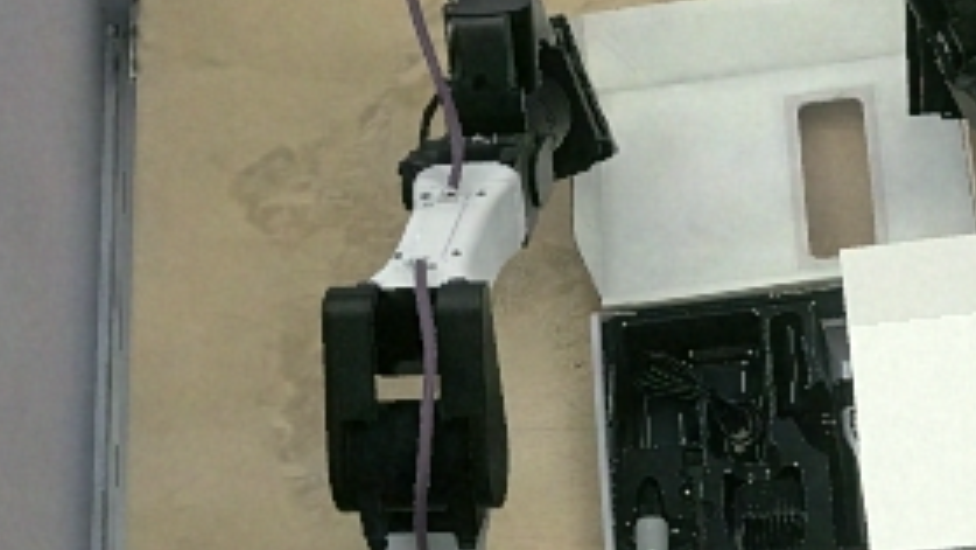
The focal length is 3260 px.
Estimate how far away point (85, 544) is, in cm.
227.7
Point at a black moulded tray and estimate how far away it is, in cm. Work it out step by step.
Position in the image: (725, 355)
Opposite edges: (609, 447), (835, 425)
Size in the image = √((835 - 609)² + (447 - 425)²) = 227 px
Actual size ≈ 15.1 cm
Distance = focal length × actual size / size in the image = 3260 × 15.1 / 227 = 216.9 cm
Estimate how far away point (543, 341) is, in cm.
226.2
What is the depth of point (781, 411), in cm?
215.9
